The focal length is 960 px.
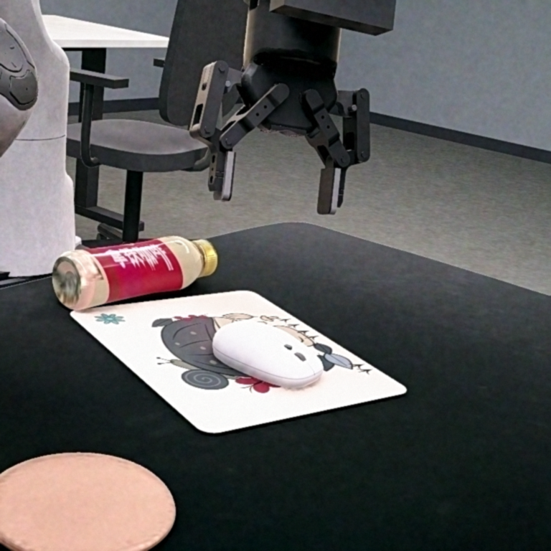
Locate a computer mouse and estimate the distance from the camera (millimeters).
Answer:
[244,342], 824 millimeters

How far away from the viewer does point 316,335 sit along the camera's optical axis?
0.930m

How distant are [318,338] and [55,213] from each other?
31.4 centimetres

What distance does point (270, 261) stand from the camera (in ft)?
3.765

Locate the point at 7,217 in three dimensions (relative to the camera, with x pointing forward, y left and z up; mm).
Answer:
(982, 273, 59)

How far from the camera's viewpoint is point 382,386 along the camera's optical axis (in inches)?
32.87

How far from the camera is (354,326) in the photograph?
3.199 ft

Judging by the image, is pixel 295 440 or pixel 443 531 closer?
pixel 443 531

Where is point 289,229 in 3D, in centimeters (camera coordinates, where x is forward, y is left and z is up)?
(129.3, -1.9, 6.2)

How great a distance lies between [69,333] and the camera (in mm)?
871

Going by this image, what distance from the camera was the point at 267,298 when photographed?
102.4 centimetres

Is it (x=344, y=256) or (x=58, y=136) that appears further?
(x=344, y=256)

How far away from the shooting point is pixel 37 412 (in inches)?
28.49

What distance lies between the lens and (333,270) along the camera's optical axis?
1.142 metres

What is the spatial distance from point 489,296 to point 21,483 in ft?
2.157

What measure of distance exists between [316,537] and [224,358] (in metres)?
0.254

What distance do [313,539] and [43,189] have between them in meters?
0.533

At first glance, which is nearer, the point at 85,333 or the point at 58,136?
the point at 85,333
